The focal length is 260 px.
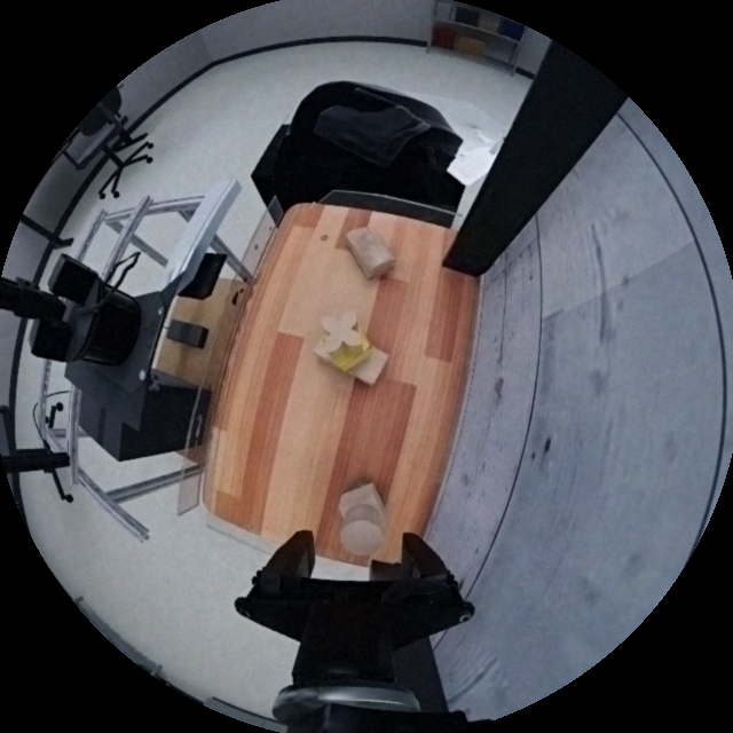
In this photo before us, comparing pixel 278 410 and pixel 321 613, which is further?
pixel 278 410

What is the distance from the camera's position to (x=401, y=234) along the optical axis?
0.886ft

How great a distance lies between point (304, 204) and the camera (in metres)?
0.28

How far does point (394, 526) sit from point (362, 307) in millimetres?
225

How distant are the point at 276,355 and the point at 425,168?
0.34 metres

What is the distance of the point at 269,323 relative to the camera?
0.26m

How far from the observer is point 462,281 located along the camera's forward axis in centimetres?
26.1

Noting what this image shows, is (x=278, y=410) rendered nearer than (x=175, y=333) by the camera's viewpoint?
Yes

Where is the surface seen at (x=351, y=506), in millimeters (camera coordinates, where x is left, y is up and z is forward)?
(12, -105, 175)

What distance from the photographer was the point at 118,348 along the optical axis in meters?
0.19

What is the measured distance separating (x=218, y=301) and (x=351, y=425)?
0.63 meters

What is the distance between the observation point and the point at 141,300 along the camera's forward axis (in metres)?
0.23

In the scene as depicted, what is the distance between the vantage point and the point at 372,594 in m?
0.08

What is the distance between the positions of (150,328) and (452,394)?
337mm

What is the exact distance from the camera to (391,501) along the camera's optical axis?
0.756 feet

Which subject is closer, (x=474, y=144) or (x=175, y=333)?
(x=474, y=144)

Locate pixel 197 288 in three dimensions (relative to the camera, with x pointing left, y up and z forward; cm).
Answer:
(21.7, 10.1, 27.4)
